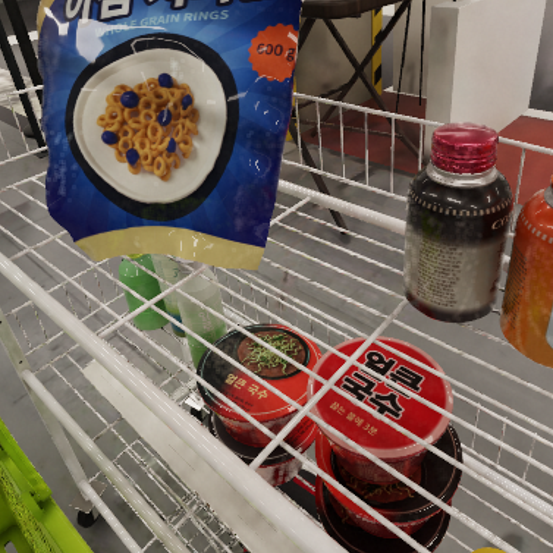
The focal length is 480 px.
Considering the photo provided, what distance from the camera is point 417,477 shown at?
0.403 metres

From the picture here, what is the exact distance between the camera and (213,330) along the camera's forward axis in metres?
0.634

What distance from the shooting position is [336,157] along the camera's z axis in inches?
78.75

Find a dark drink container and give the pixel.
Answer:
[446,280]

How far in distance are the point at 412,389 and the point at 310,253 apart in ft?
3.690

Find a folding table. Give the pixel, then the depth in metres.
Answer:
(316, 8), 1.037 metres

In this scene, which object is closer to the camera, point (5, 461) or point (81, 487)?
point (5, 461)

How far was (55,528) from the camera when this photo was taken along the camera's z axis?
0.394 metres

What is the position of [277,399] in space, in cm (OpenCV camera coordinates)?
(0.3, 11.0, 47.1)

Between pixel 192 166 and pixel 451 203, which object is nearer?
pixel 451 203

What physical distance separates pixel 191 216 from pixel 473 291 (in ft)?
0.671

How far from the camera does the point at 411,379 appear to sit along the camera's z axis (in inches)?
15.46

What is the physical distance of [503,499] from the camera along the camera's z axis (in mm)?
889

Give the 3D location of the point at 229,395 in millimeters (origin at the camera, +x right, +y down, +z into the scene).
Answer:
(-42, 107, 479)

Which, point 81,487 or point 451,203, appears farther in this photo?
point 81,487

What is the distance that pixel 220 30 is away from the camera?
30.7cm

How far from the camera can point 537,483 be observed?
0.901m

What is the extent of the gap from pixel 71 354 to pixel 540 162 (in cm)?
173.6

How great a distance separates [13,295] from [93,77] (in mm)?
1325
